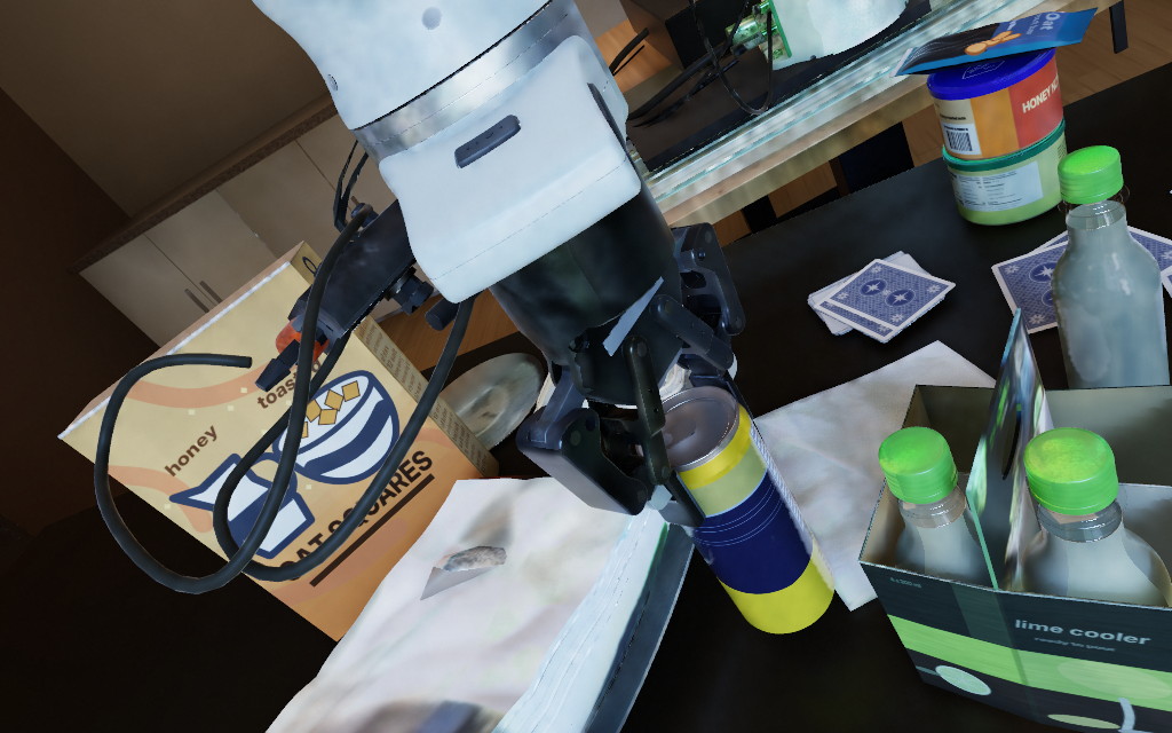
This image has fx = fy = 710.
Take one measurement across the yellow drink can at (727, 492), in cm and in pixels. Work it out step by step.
Real size ≈ 14.8 cm
Edge pixels: (674, 394), (801, 629)
Apparent size = √((801 - 674)² + (629 - 394)²) = 267 px
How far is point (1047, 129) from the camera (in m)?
0.538
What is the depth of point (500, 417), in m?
0.758
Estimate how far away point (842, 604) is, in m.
0.417
